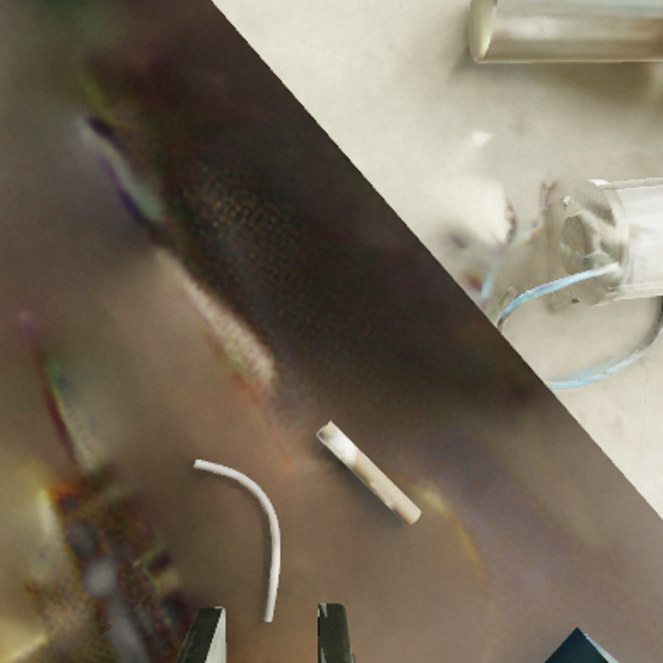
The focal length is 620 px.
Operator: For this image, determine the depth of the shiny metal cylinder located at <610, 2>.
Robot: 768 millimeters
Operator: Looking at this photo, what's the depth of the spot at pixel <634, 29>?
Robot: 788 millimeters
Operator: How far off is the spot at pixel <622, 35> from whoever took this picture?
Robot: 792 millimeters
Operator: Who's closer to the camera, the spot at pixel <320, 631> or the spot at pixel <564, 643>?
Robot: the spot at pixel <320, 631>
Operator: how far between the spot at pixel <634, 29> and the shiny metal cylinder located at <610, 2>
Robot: 48 millimeters
